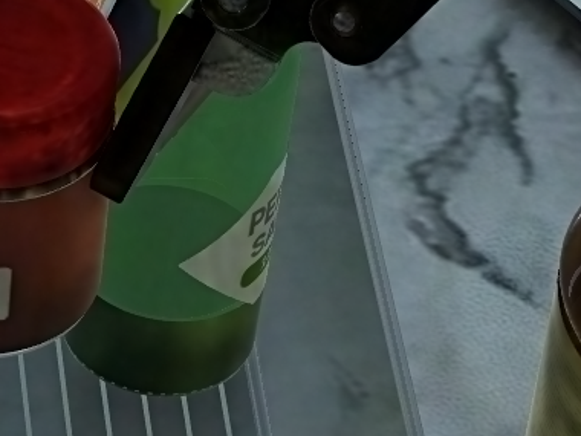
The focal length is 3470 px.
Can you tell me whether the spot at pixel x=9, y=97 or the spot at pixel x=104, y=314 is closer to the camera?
The spot at pixel x=9, y=97
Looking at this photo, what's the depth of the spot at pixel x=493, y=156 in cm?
~92.5 centimetres
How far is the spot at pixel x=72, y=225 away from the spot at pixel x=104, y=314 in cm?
~22.8 centimetres
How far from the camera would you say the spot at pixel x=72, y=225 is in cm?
~59.7 centimetres
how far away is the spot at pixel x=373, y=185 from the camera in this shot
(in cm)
~91.2 centimetres
